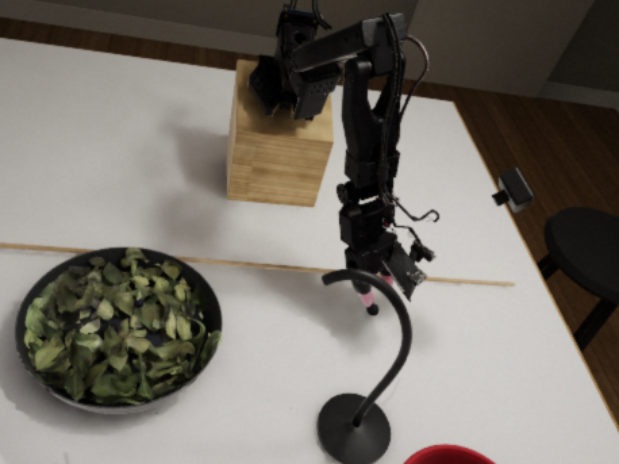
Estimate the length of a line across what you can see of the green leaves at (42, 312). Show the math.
True size ≈ 6.1 cm
Edges: (25, 321), (75, 297)
Size in pixels = √((75 − 25)² + (321 − 297)²) = 55 px
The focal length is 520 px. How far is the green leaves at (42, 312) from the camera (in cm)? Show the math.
Depth = focal length × true size ÷ size in pixels = 520 × 6.1 ÷ 55 = 57.7 cm
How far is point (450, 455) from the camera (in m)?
0.515
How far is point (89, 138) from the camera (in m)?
0.810
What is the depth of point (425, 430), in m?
0.607
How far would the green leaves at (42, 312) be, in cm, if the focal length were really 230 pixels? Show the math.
Depth = focal length × true size ÷ size in pixels = 230 × 6.1 ÷ 55 = 25.5 cm
